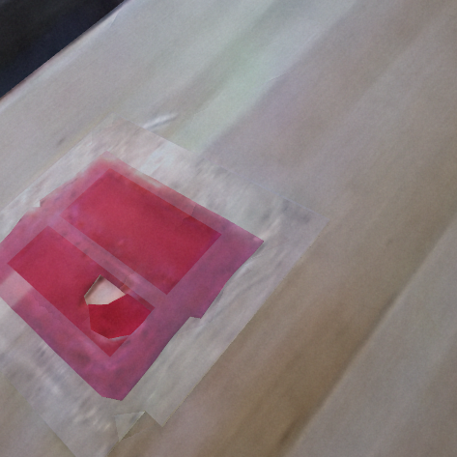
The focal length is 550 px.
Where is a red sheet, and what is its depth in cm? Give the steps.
Location: (23, 279)
Edges: (8, 379), (242, 175)
Apparent size = √((242 - 8)² + (379 - 175)²) = 310 px
Actual size ≈ 19.7 cm
Depth = focal length · actual size / apparent size = 550 · 19.7 / 310 = 35.0 cm
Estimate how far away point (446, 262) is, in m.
0.306
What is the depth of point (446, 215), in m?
0.325
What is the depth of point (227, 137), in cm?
41.3
